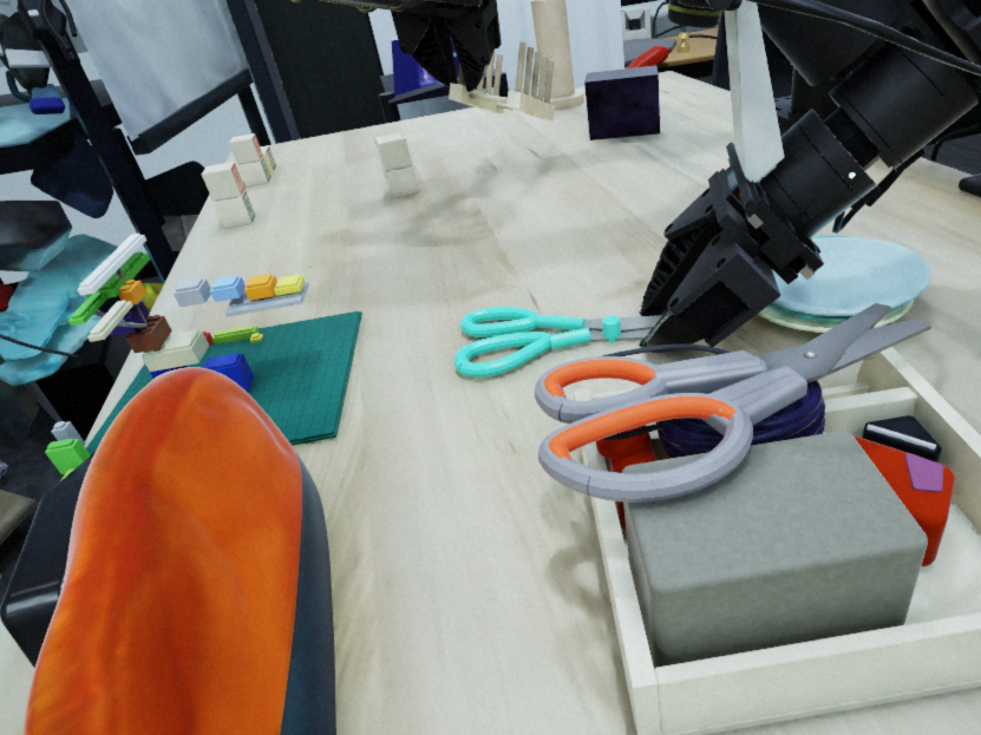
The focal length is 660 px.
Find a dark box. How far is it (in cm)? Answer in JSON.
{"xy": [629, 115], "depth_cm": 85.0}
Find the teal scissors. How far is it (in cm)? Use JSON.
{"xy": [517, 326], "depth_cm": 47.2}
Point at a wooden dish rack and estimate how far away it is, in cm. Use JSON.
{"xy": [520, 103], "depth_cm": 69.7}
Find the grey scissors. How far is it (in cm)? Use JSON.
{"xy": [672, 386], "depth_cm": 27.8}
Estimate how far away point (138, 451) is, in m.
0.241
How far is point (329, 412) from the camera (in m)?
0.415
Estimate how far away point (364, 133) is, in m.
1.048
